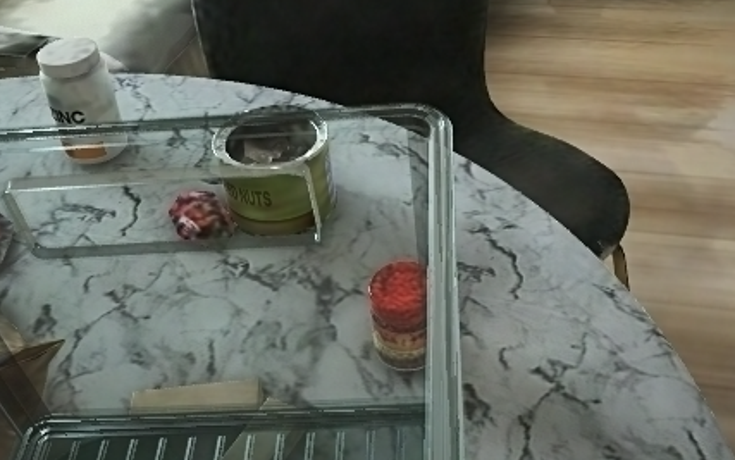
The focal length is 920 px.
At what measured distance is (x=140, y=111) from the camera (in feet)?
2.76

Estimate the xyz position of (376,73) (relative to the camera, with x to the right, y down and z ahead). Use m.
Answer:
(0.013, -0.229, 1.344)

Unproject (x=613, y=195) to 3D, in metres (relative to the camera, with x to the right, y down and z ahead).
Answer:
(0.309, -0.043, 1.145)

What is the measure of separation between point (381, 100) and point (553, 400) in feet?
2.82

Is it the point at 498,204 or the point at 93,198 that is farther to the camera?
the point at 93,198

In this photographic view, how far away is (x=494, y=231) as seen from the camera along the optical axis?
67.2 centimetres

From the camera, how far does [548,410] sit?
0.54 meters

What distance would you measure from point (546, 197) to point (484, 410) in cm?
66.1

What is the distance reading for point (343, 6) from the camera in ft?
4.23

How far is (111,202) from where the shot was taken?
0.74 metres

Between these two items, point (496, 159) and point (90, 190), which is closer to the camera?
point (90, 190)

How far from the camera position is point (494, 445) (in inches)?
20.77

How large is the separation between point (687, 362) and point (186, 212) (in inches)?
42.54

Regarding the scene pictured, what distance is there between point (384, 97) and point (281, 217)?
0.71 meters

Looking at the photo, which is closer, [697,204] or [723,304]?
[723,304]

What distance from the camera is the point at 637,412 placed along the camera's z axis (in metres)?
0.54

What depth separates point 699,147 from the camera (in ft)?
6.49
